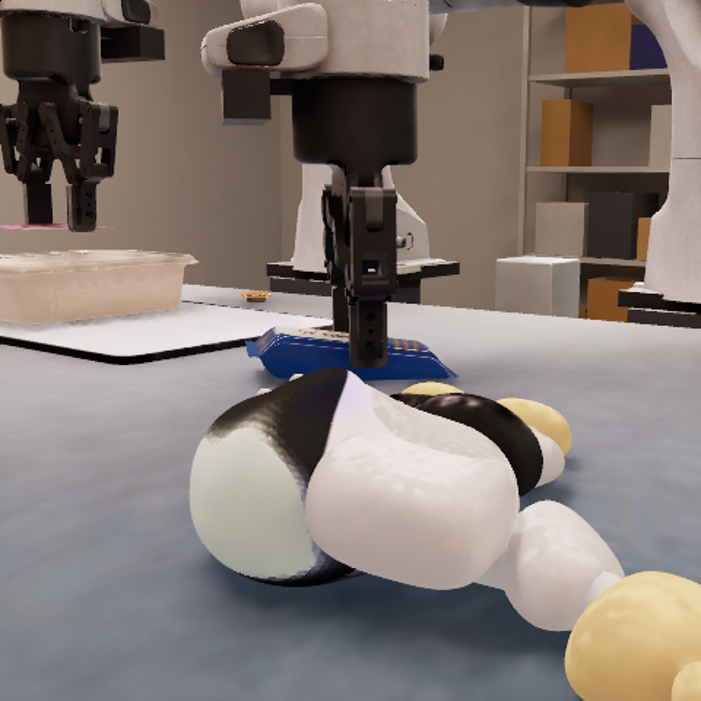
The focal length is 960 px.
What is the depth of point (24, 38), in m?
0.75
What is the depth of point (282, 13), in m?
0.52
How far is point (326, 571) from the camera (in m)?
0.27
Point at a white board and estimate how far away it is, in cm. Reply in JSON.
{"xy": [114, 336], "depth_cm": 69.4}
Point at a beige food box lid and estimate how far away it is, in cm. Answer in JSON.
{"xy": [92, 256], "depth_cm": 84.3}
